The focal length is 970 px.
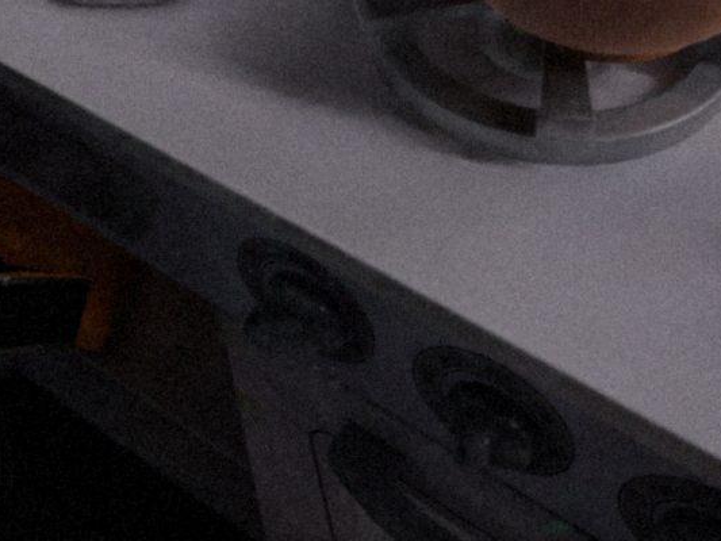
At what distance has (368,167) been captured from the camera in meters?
0.311

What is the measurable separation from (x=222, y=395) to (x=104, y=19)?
0.266 m

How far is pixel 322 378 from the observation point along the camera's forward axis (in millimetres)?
372

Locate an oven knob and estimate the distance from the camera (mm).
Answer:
[486,436], 293 mm

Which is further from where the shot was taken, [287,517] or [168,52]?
[287,517]

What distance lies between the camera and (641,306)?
0.279m

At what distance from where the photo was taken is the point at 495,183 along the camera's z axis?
0.307 m

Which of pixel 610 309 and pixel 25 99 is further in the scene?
pixel 25 99

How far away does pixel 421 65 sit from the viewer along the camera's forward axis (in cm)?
32.3

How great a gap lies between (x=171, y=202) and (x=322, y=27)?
84 mm

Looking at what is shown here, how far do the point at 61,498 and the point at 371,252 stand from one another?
49.9 centimetres

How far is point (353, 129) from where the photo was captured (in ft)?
1.053

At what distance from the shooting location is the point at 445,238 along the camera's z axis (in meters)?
0.293

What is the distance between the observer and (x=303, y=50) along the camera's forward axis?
1.130ft

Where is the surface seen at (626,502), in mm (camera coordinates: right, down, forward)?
(82, 72, 302)

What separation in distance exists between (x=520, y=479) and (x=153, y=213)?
164 mm

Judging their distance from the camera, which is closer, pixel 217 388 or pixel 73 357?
pixel 217 388

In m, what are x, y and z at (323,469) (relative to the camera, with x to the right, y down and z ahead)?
(-0.017, 0.090, 0.440)
